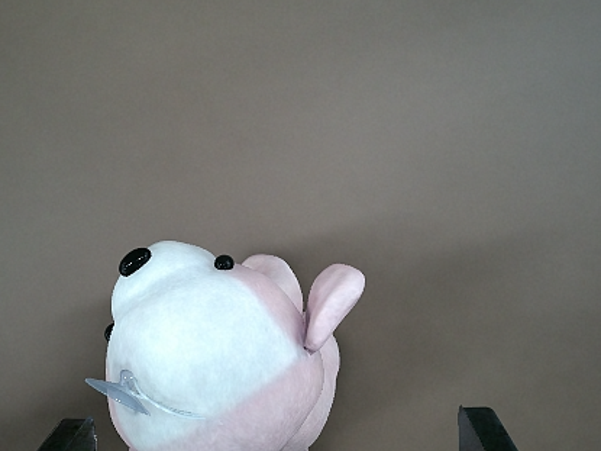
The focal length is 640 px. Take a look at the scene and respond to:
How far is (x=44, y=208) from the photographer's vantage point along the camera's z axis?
1.432ft

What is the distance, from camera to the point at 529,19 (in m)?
0.432

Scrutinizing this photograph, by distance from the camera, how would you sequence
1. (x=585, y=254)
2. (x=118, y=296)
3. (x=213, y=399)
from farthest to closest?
1. (x=585, y=254)
2. (x=118, y=296)
3. (x=213, y=399)

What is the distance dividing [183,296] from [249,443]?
6.8 centimetres

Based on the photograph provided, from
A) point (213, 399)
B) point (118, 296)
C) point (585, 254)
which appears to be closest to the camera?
point (213, 399)

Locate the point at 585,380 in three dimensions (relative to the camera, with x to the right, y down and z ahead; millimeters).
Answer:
(189, 102, 428)

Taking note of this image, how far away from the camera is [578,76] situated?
431 mm

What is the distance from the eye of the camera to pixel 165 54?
437 mm

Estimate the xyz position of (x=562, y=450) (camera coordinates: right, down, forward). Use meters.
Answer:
(0.173, 0.148, 0.427)

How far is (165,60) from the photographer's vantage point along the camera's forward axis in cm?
43.6

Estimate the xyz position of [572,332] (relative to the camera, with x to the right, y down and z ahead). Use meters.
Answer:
(0.181, 0.071, 0.429)

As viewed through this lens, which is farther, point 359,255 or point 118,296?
point 359,255

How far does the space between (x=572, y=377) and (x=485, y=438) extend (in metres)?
0.335

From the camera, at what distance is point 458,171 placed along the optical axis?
1.416 feet

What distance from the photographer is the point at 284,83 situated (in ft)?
1.426

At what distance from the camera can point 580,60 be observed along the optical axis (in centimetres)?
43.1

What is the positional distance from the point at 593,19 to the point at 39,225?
15.79 inches

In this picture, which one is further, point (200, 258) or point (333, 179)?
point (333, 179)

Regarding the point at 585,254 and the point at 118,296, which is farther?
the point at 585,254

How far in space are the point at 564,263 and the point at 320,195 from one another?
0.168 m

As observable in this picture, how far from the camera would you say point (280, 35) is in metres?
0.435

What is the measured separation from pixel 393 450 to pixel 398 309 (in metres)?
0.093

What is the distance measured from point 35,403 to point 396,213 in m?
0.278
